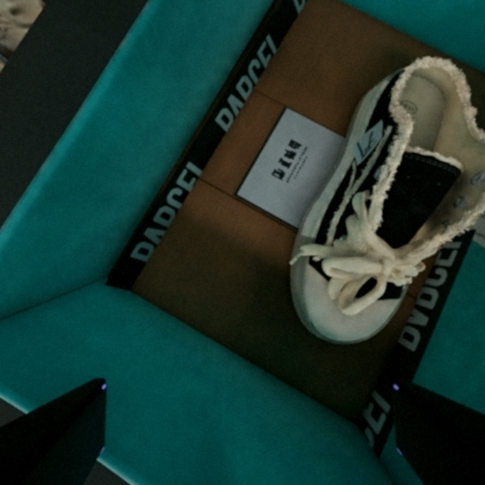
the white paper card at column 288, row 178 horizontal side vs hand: right
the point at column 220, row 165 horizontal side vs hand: left
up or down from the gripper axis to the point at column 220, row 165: up
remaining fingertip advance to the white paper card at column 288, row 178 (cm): 17.1
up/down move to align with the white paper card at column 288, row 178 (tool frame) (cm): up by 11.0
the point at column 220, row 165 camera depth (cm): 26.0
